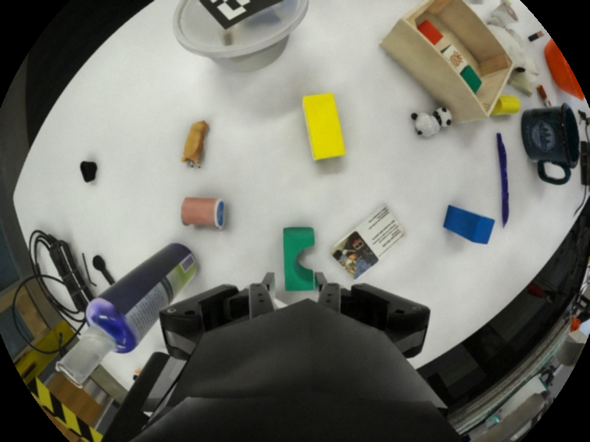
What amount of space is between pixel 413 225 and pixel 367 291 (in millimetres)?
153

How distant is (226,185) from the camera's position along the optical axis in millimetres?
219

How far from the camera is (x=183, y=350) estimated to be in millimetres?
82

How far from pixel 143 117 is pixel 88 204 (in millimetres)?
161

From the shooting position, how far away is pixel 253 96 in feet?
0.644

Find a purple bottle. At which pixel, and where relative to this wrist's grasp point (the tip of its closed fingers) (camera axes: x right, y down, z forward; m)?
[126,311], offset (-0.122, 0.011, -0.070)

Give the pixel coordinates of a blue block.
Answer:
(475, 230)

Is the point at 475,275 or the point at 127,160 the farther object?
the point at 475,275

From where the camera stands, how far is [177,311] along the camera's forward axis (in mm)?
89

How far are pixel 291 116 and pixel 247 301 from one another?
176 millimetres

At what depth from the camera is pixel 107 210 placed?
223mm

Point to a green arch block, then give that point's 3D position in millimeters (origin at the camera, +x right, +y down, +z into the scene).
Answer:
(293, 276), at (-2, 56, 213)

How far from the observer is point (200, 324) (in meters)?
0.088

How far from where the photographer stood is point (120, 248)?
9.31 inches

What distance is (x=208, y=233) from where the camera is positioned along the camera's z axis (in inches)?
9.14

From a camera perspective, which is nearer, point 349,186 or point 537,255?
point 349,186

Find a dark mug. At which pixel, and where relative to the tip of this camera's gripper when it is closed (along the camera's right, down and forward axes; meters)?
(531, 153), offset (0.391, -0.166, 0.008)

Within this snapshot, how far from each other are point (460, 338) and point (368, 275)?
286mm

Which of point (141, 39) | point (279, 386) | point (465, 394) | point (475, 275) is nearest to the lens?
point (279, 386)

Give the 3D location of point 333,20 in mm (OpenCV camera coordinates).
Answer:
(44, -231, 172)

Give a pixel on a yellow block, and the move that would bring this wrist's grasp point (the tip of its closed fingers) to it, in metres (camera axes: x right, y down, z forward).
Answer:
(321, 110), offset (0.024, -0.153, -0.010)

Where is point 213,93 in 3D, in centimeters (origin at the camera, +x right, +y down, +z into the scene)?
(-8.8, -13.7, 19.4)
